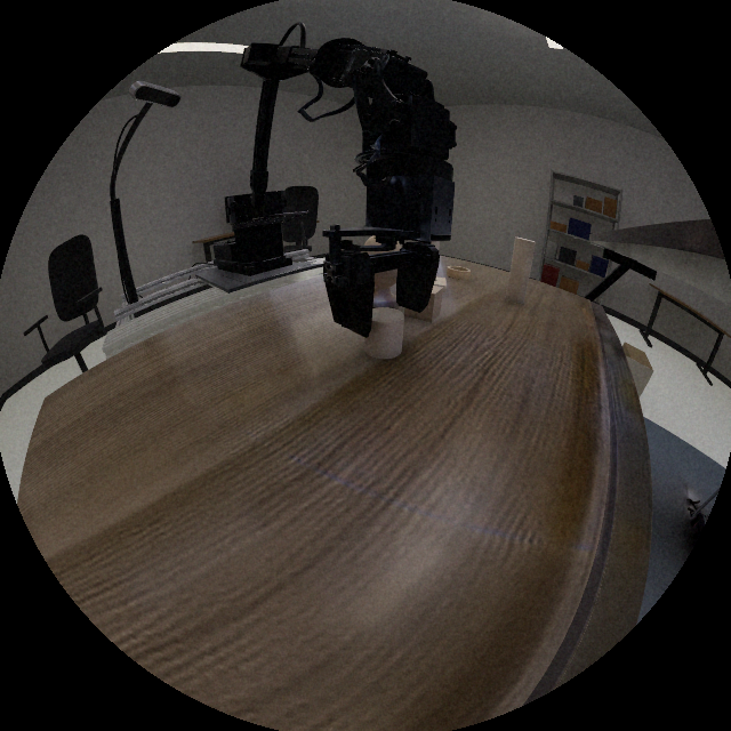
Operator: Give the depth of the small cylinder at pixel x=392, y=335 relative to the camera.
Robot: 7.0 in.
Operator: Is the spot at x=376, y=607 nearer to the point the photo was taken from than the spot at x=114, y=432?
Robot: Yep.
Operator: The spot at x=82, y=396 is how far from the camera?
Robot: 5.4 in.
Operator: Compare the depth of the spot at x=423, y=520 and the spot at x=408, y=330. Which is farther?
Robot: The spot at x=408, y=330.
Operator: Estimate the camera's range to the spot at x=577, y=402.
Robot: 5.6 in.
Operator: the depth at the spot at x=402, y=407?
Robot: 5.8 in.
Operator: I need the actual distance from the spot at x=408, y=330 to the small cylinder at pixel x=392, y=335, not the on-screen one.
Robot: 2.2 in.
